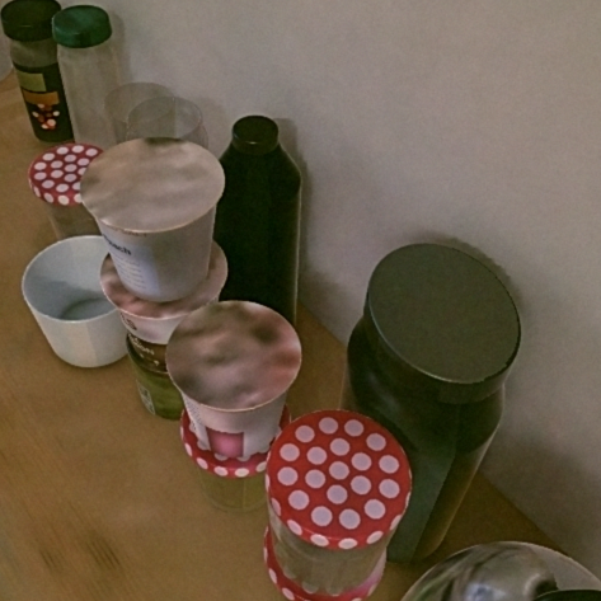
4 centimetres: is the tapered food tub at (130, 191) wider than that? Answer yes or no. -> Yes.
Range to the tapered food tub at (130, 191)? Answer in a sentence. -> The photo places the tapered food tub at (130, 191) at a depth of 46.6 centimetres.
